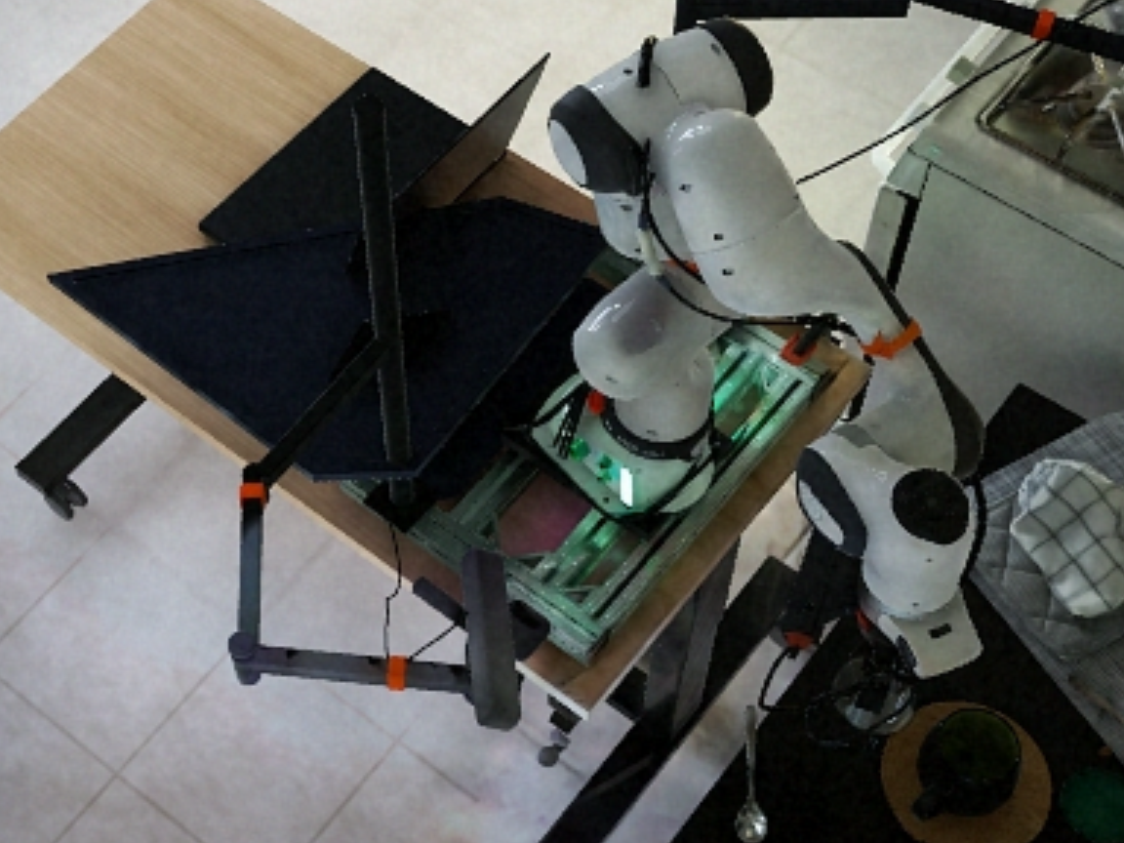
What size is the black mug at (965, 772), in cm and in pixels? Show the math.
Real span: about 11.4 cm
Edges: (965, 709), (965, 815)
Span in the image = 815 - 709 = 106 px
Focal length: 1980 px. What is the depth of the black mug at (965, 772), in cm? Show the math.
Depth = focal length * real span / span in the image = 1980 * 11.4 / 106 = 212.9 cm
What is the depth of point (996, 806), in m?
2.117
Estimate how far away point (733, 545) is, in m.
2.489
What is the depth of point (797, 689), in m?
2.279
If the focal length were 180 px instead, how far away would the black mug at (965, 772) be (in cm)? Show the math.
Depth = focal length * real span / span in the image = 180 * 11.4 / 106 = 19.4 cm
